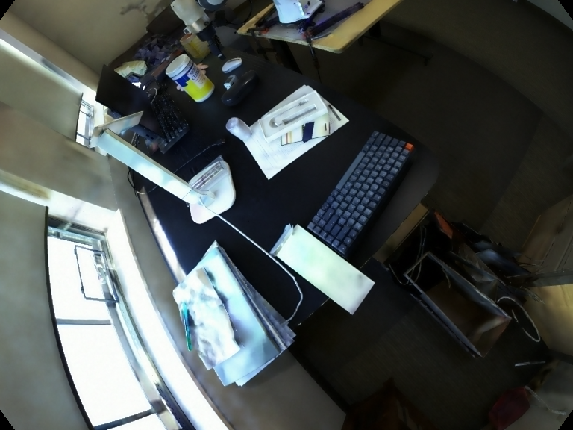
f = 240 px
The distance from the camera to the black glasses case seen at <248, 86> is 774 mm.
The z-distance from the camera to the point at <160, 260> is 909 mm.
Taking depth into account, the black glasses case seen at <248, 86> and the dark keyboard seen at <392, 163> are 585 mm apart.
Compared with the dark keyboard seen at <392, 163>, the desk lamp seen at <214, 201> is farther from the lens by 201 mm.
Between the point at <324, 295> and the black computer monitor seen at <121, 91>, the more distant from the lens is the black computer monitor seen at <121, 91>.
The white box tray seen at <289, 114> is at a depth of 672 mm.
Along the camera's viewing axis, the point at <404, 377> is 944 mm out.
